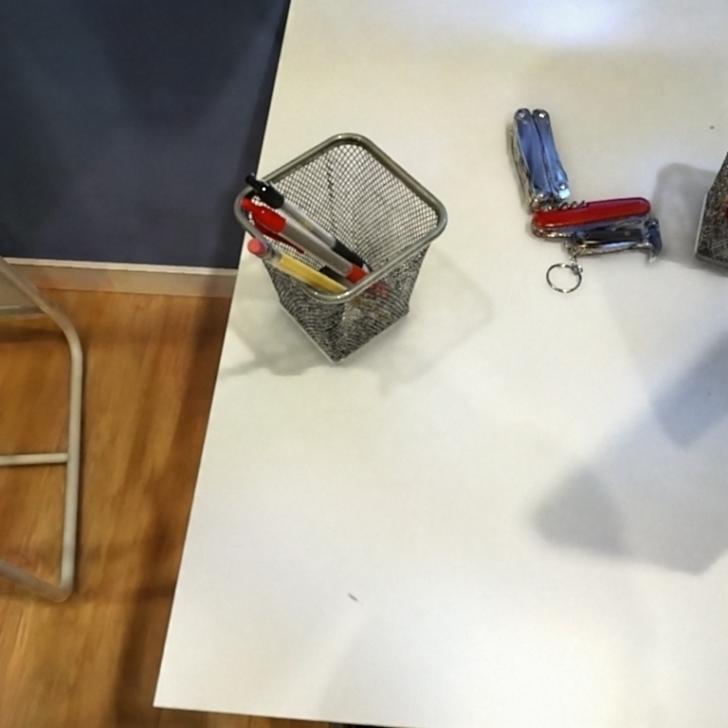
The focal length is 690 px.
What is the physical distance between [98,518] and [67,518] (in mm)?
47

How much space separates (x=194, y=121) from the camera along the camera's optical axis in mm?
989

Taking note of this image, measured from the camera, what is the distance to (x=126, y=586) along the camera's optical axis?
3.658 feet

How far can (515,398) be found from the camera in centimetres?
46.5

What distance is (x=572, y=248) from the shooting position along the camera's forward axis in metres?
0.516

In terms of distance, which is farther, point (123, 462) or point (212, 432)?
point (123, 462)

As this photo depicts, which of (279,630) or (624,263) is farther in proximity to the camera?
(624,263)

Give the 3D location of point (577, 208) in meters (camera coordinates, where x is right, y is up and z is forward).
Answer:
(0.162, 0.118, 0.520)

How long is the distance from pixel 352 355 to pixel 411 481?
96 millimetres

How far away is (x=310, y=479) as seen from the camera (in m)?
0.438

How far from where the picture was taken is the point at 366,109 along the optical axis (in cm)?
59.2

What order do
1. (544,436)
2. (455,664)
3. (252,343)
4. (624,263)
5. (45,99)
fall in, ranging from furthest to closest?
(45,99), (624,263), (252,343), (544,436), (455,664)

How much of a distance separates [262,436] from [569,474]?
0.655 ft

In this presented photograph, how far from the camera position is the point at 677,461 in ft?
1.457

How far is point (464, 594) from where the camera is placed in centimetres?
40.5

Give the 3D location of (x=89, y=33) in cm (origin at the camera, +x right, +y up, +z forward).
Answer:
(-34.7, 41.8, 87.0)

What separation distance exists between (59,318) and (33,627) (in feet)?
1.717
